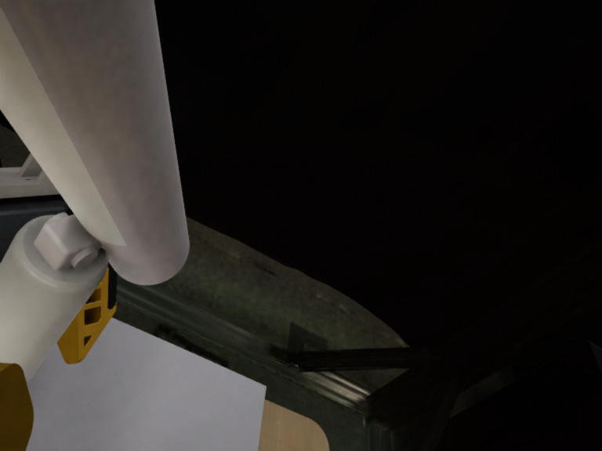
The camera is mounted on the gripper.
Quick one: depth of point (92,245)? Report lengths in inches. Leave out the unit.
5.2
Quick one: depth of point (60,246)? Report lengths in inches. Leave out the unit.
5.0
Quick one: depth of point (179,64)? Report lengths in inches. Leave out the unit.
39.5
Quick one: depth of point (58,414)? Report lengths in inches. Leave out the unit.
18.5
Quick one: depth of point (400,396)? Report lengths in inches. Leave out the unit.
58.7
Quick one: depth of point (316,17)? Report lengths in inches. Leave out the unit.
36.6
